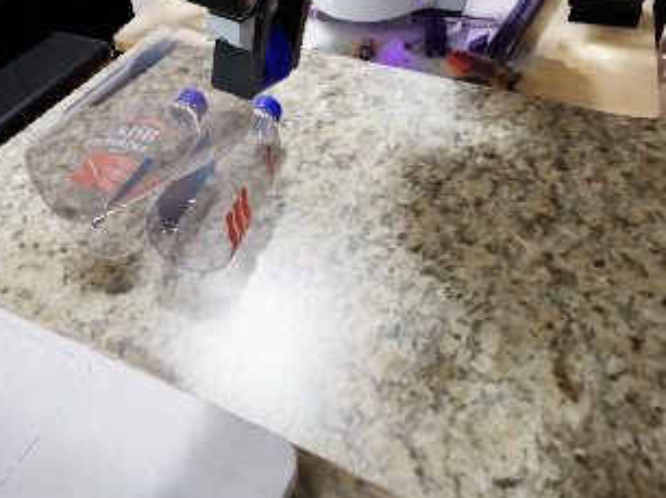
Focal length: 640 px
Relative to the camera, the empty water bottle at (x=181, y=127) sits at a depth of 10.9 inches.
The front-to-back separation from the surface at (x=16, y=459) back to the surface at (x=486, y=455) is 6.1 inches.
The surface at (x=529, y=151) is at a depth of 22.3 inches.
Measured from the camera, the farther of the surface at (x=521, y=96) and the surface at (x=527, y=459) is the surface at (x=521, y=96).
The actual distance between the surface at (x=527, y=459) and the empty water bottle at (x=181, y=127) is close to 10.2 inches.
